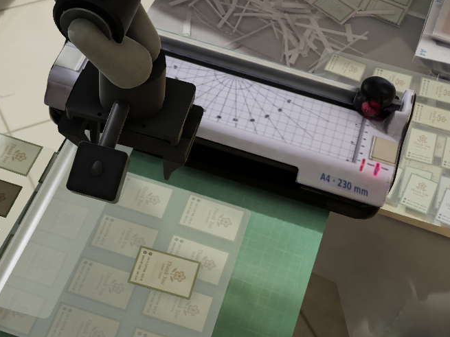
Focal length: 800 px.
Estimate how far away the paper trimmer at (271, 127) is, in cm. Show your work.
Physical size ≈ 14.0 cm
Endpoints: (258, 188), (285, 65)
Size in pixels = √((285 − 258)² + (188 − 65)²) = 126 px
Depth = focal length × physical size ÷ size in pixels = 800 × 14.0 ÷ 126 = 88.9 cm
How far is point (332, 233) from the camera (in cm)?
130.7
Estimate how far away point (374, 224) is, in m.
1.248
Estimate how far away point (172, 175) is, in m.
0.887
